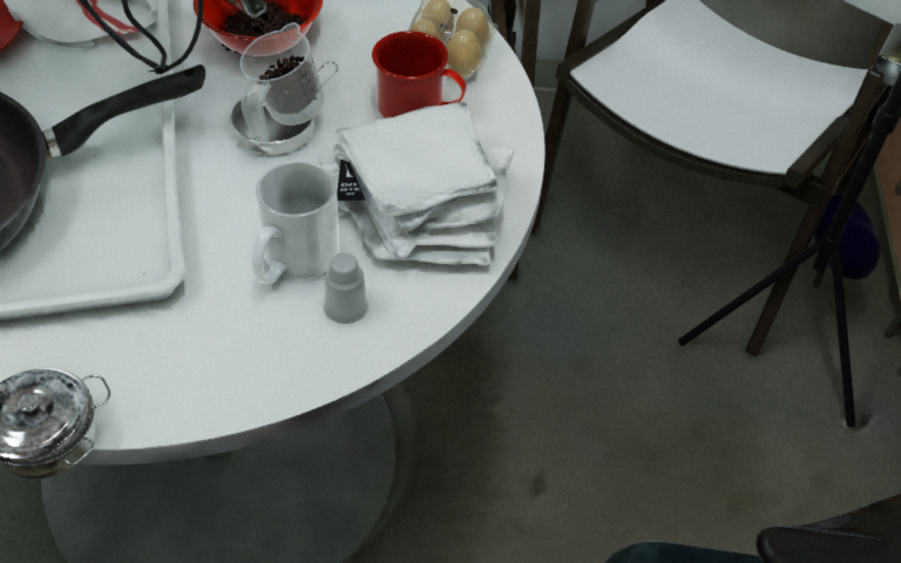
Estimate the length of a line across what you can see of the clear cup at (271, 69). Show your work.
Real size ≈ 10.7 cm
Edge pixels: (258, 38), (295, 124)
Size in the image = √((295 − 258)² + (124 − 38)²) = 94 px
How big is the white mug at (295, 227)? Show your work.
Real size ≈ 12.4 cm
Edge pixels: (295, 160), (295, 278)
Size in the image = 278 − 160 = 118 px
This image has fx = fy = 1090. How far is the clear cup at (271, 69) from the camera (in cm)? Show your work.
Distance from the camera = focal length × real size ÷ size in the image = 1090 × 10.7 ÷ 94 = 124.1 cm
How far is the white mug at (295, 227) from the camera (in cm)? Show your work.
Distance from the camera = focal length × real size ÷ size in the image = 1090 × 12.4 ÷ 118 = 114.5 cm
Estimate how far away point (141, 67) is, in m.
1.367
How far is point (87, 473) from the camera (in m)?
1.783
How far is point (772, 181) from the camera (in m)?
1.710
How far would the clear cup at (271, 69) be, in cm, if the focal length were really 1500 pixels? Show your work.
Distance from the camera = focal length × real size ÷ size in the image = 1500 × 10.7 ÷ 94 = 170.7 cm
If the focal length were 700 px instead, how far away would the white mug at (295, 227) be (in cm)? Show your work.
Distance from the camera = focal length × real size ÷ size in the image = 700 × 12.4 ÷ 118 = 73.6 cm
